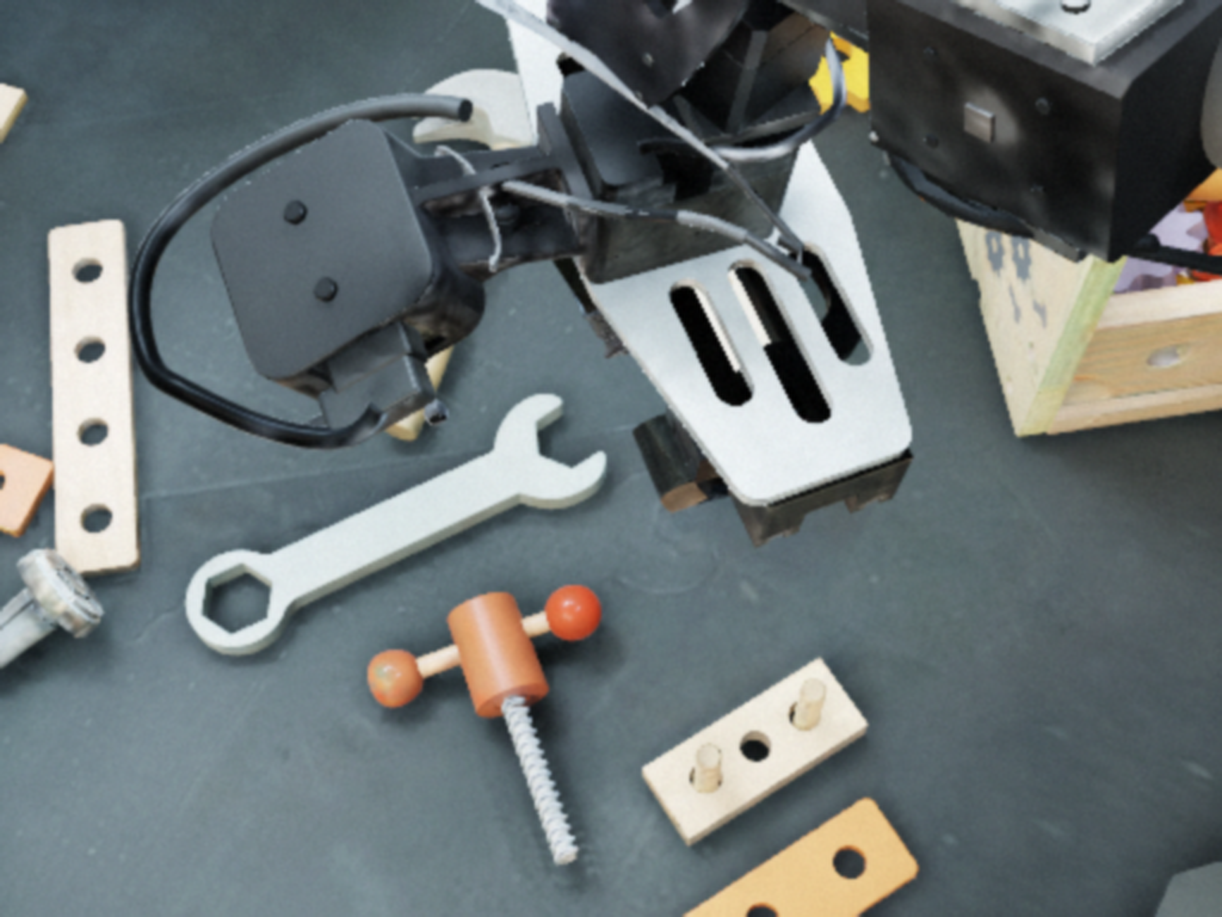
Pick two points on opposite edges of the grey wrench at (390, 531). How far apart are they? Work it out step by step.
Physical size ≈ 14.1 cm
Endpoints: (194, 630), (542, 456)
Apparent size = √((542 − 194)² + (630 − 456)²) = 389 px
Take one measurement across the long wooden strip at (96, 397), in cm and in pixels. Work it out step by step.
Physical size ≈ 3.1 cm
Endpoints: (53, 399), (133, 397)
Apparent size = √((133 − 53)² + (399 − 397)²) = 80 px
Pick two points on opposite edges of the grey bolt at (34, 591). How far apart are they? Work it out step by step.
Physical size ≈ 2.8 cm
Endpoints: (22, 558), (49, 632)
Apparent size = √((49 − 22)² + (632 − 558)²) = 79 px
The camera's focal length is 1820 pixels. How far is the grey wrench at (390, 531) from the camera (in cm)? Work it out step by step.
Depth = focal length × physical size / apparent size = 1820 × 14.1 / 389 = 66.0 cm
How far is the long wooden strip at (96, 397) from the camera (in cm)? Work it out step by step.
Depth = focal length × physical size / apparent size = 1820 × 3.1 / 80 = 70.5 cm
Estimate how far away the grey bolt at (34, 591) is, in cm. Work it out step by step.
Depth = focal length × physical size / apparent size = 1820 × 2.8 / 79 = 64.5 cm
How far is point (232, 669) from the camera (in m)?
0.659
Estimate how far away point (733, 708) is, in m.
0.649
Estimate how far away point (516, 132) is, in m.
0.725
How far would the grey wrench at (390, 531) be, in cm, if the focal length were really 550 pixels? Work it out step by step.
Depth = focal length × physical size / apparent size = 550 × 14.1 / 389 = 19.9 cm
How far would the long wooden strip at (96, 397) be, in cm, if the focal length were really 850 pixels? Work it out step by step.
Depth = focal length × physical size / apparent size = 850 × 3.1 / 80 = 32.9 cm
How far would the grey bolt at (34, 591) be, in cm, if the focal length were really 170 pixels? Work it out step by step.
Depth = focal length × physical size / apparent size = 170 × 2.8 / 79 = 6.0 cm
